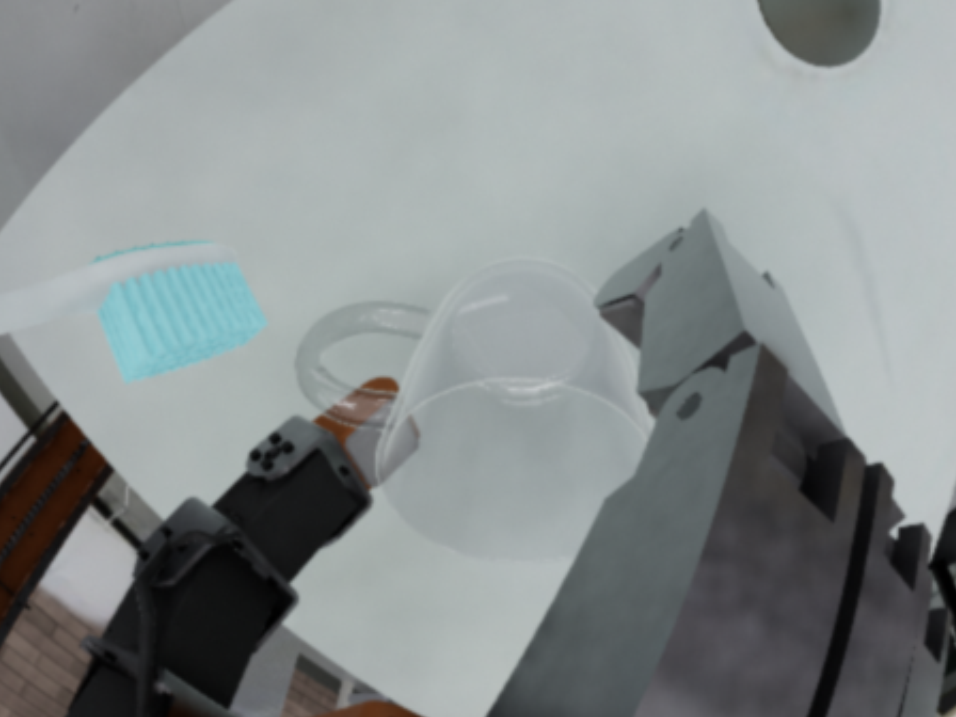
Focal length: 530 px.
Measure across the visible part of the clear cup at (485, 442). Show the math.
Actual span ≈ 9.1 cm
Endpoints: (444, 299), (521, 565)
Apparent span = √((521 - 444)² + (565 - 299)²) = 277 px
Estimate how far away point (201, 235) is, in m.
0.228
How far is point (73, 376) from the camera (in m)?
0.286
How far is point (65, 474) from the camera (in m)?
0.646
